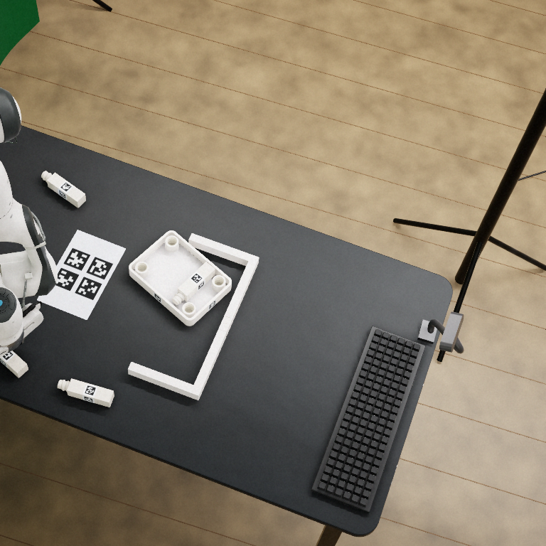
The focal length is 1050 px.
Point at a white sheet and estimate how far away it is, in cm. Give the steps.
Location: (85, 260)
Edges: (59, 261), (105, 287)
Apparent size = √((105 - 59)² + (287 - 261)²) = 53 px
True size ≈ 13.0 cm
Distance from the camera = focal length × true size / apparent size = 1050 × 13.0 / 53 = 257.5 cm
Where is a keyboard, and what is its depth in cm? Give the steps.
Location: (361, 419)
Edges: (341, 408), (397, 429)
Apparent size = √((397 - 341)² + (429 - 408)²) = 60 px
True size ≈ 13.4 cm
Distance from the camera = focal length × true size / apparent size = 1050 × 13.4 / 60 = 234.5 cm
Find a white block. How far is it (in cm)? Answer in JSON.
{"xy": [10, 357], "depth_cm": 236.0}
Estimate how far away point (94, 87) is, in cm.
369.5
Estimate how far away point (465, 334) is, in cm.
334.1
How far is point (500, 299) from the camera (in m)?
3.412
